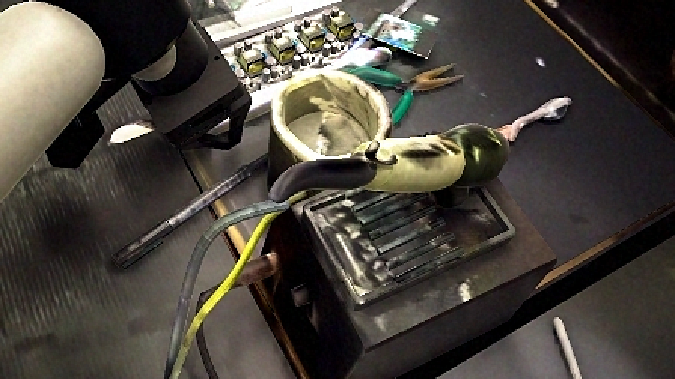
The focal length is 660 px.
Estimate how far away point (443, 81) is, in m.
0.63
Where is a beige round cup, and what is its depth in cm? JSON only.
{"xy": [359, 106], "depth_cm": 51.4}
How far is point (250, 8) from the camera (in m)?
0.65
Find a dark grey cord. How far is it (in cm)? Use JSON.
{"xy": [235, 217], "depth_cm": 27.1}
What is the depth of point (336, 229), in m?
0.40
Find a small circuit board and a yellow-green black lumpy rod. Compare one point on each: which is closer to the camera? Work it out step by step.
Small circuit board: pixel (419, 42), depth ~ 64.2 cm
Yellow-green black lumpy rod: pixel (437, 170), depth ~ 34.5 cm
Comparison: 34.5 < 64.2
Closer: yellow-green black lumpy rod
